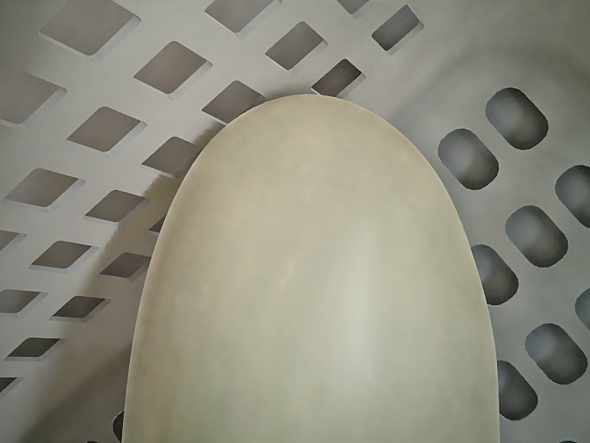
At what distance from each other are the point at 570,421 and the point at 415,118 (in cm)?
5.2

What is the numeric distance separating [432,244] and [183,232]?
1.10 inches

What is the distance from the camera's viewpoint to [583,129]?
0.387 ft

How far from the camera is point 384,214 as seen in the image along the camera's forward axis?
0.086 metres

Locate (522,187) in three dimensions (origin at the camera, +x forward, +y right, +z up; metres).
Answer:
(0.121, 0.035, 0.005)

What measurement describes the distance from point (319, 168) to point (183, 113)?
0.018m

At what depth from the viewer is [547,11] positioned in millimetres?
107

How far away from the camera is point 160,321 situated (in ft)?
0.296

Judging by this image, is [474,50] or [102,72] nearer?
[102,72]

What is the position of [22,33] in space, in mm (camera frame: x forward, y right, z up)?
(68, -23, 16)

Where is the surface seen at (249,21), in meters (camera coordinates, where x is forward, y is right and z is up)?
(0.134, -0.008, 0.034)

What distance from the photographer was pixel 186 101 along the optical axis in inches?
3.56

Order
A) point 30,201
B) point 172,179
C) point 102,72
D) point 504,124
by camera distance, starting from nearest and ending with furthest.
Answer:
1. point 102,72
2. point 172,179
3. point 504,124
4. point 30,201

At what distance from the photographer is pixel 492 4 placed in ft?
0.351

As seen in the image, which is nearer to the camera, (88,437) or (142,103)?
(142,103)

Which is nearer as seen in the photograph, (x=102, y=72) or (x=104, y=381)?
(x=102, y=72)

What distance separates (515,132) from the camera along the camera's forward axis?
126mm

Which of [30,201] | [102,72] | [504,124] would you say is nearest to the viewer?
[102,72]

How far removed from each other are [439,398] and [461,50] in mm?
55

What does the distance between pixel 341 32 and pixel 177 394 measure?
1.85 inches

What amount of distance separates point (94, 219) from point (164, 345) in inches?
0.86

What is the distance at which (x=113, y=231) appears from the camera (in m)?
0.106

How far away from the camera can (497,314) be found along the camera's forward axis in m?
0.123
